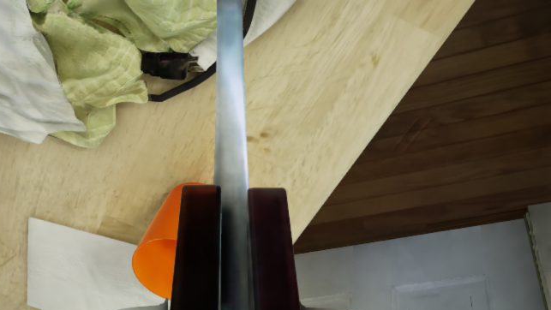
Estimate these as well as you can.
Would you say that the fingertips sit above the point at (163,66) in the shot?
no
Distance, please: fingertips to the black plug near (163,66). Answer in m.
0.407 metres
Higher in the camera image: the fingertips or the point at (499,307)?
the fingertips
